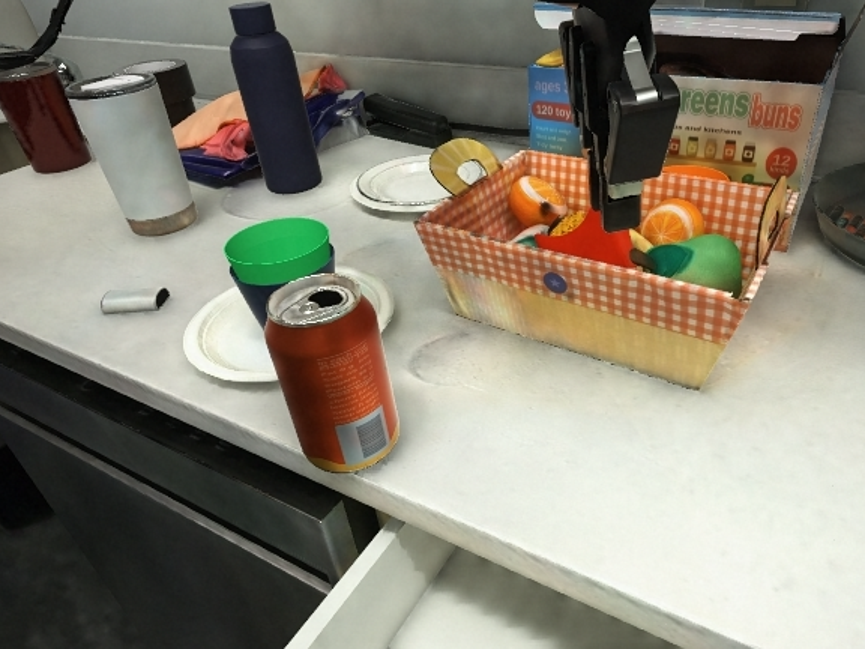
[INFO] physical length of the red soda can: 12.9 cm.
[INFO] the red soda can aperture needed: 6.4 cm.
[INFO] the white tumbler at 158,188 longest visible dimension: 15.8 cm.
